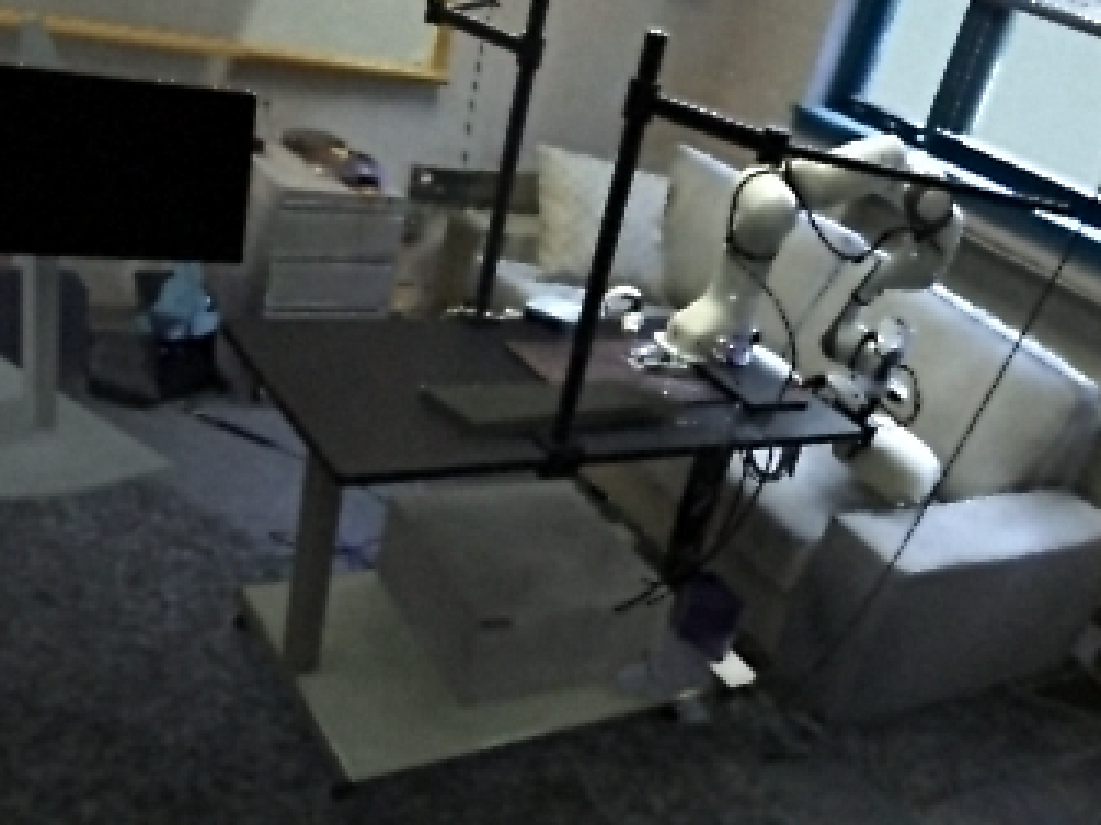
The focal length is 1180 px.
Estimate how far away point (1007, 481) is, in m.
3.047
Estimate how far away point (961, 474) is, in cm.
311.6
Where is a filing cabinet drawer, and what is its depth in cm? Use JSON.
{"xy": [294, 235], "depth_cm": 332.0}
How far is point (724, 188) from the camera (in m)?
3.962
